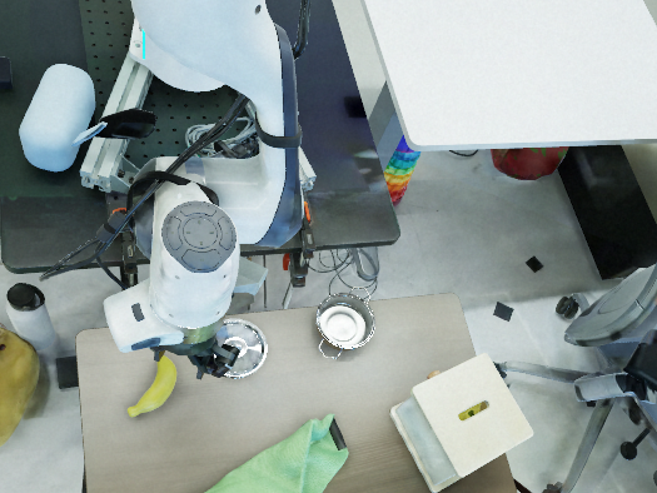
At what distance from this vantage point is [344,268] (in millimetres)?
1972

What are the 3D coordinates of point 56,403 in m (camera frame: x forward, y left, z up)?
(1.629, 0.628, -0.373)

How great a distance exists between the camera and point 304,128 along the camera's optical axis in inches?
48.24

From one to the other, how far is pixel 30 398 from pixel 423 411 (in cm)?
104.2

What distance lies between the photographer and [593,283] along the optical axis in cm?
216.0

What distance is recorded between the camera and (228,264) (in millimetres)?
670

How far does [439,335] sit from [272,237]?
1.591 ft

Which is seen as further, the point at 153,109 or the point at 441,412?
the point at 153,109

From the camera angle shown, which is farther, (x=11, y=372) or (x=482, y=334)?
(x=482, y=334)

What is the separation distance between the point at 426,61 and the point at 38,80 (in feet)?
2.41

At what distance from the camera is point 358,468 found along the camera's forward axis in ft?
3.27

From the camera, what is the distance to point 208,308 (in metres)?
0.71

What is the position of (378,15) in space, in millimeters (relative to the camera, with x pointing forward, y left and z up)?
(1464, -113, 492)

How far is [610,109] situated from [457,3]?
430 mm

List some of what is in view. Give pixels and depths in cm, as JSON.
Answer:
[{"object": "silver pot", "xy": [338, 319], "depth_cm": 111.3}, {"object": "toy banana", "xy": [168, 379], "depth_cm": 97.5}, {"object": "pale blue rounded capsule", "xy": [43, 129], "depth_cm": 99.6}, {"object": "wooden box", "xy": [433, 449], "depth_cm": 96.7}]

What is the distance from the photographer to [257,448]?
3.221 ft

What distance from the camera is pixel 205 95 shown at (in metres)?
1.19

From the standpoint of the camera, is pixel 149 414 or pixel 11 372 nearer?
pixel 149 414
